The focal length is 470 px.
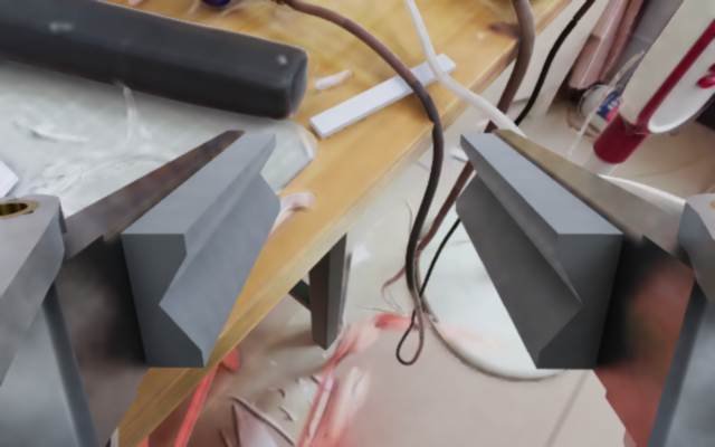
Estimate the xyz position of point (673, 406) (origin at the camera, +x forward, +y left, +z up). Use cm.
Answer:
(4.8, -3.2, -1.8)

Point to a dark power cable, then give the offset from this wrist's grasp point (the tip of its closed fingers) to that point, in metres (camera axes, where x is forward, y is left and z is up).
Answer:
(299,5), offset (0.077, 0.026, 0.076)

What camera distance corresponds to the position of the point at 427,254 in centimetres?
94.3

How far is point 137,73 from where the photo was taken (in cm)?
16.5

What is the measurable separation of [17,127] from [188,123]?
0.056 meters

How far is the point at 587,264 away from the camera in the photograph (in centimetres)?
5.6

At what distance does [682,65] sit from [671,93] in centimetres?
3.6

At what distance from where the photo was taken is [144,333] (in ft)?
0.200

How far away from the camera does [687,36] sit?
44.5cm

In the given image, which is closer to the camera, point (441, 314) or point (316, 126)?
point (316, 126)

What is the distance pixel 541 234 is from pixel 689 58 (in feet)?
1.660

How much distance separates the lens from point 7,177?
145 mm

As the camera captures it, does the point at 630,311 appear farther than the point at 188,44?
No

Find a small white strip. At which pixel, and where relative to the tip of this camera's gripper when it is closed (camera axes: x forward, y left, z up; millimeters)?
(392,92), offset (64, -11, 37)

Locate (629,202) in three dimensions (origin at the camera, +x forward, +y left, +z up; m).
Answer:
(0.062, -0.036, 0.003)

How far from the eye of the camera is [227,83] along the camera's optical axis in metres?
0.161

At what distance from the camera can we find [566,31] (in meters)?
0.288

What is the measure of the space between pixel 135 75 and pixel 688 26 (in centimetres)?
49.4

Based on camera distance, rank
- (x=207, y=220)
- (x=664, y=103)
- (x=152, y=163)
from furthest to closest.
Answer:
(x=664, y=103)
(x=152, y=163)
(x=207, y=220)
